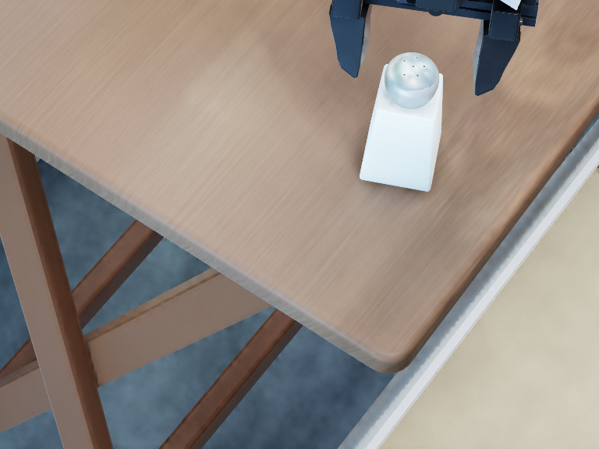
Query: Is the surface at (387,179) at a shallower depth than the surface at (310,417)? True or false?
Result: True
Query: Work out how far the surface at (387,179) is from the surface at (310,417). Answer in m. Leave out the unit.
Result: 0.73
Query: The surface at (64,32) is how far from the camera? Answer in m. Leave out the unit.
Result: 1.22
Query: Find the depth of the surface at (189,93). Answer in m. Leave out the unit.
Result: 1.20
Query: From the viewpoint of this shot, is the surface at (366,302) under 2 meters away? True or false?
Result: True
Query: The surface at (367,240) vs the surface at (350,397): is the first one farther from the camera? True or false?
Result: False
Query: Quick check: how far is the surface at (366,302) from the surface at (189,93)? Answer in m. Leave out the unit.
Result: 0.14
